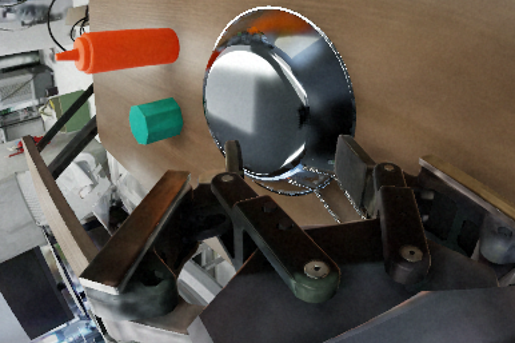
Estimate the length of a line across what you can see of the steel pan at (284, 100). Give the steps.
Actual span ≈ 12.9 cm
Endpoints: (271, 6), (287, 195)
Span in the image = √((287 − 271)² + (195 − 6)²) = 190 px
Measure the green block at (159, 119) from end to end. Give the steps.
Actual span ≈ 5.2 cm
Endpoints: (130, 127), (181, 114)
Span in the image = √((181 − 130)² + (127 − 114)²) = 53 px
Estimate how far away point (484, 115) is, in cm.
12.8
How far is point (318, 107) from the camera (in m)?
0.185
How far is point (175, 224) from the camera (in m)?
0.111
